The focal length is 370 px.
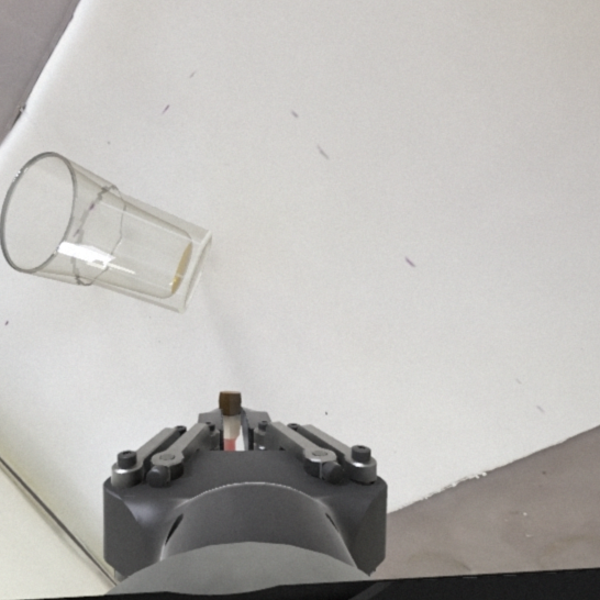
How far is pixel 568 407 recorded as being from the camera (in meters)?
0.312

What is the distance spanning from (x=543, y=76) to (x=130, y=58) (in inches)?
9.74

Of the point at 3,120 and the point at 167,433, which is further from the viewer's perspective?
the point at 3,120

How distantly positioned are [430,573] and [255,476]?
369 mm

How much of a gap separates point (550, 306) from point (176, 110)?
11.13 inches

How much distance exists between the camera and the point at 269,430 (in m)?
0.153

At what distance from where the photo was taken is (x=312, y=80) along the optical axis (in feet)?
0.797

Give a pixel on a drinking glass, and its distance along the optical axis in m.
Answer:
(109,228), 0.211 m

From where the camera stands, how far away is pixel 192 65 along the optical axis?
239 millimetres

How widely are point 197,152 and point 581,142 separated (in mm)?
228

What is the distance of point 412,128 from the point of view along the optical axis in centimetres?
25.2

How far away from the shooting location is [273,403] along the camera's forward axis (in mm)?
320

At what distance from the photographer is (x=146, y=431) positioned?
0.336 metres

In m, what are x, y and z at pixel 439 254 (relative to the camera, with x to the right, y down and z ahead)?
(0.080, -0.027, 0.276)

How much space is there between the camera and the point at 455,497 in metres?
0.355

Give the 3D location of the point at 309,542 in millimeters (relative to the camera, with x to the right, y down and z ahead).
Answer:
(-1, 49, 72)
